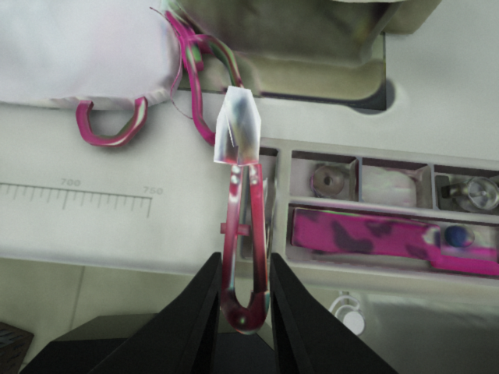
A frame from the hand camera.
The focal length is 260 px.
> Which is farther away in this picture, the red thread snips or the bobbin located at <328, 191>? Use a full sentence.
Of the pair the red thread snips and the bobbin located at <328, 191>, the one farther out is the bobbin.
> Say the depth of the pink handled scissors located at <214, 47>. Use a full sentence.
The depth of the pink handled scissors located at <214, 47> is 6 inches.
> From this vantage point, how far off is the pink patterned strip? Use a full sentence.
From the viewpoint of this photo, the pink patterned strip is 6 inches away.
